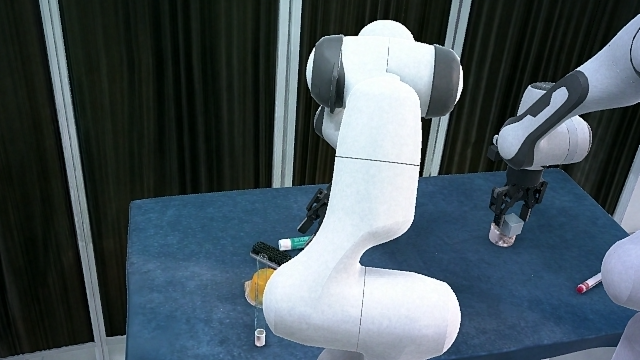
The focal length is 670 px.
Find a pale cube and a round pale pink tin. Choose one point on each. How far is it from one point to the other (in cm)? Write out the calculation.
Pale cube: at (512, 221), depth ≈ 152.0 cm
Round pale pink tin: at (510, 241), depth ≈ 155.4 cm
Gap across the image ≈ 4.9 cm
Depth gap = 155.4 - 152.0 = 3.4 cm
Total distance = √(gap across the image² + depth gap²) = √(4.9² + 3.4²) = 6.0 cm
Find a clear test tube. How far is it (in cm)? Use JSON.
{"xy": [259, 309], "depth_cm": 120.3}
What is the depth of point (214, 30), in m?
1.623
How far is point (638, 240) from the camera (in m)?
0.955
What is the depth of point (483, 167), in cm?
226.5
